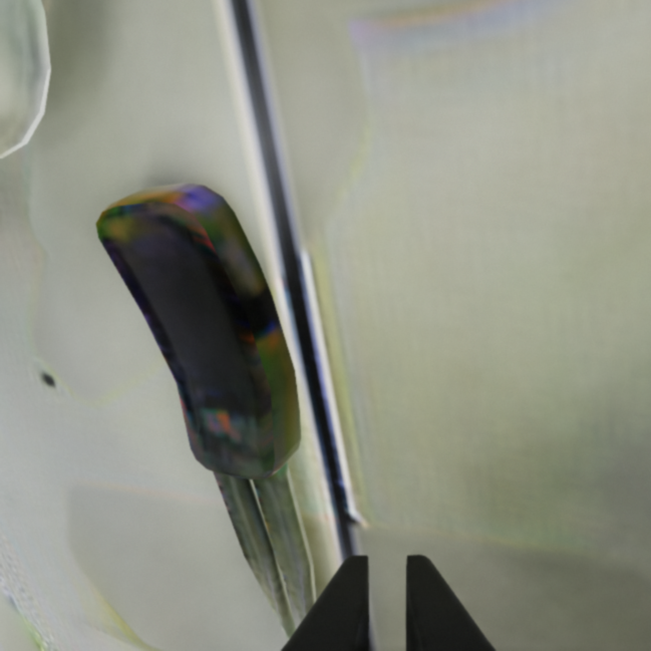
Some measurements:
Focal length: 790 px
How much lateral travel brings the tool tip in line with the spot at pixel (280, 534)?
Left by 2.2 cm
I need to center on the spot at pixel (227, 316). Shift left or right?
Left
The spot at pixel (253, 506) closer than 7 cm to the fingertips?
Yes
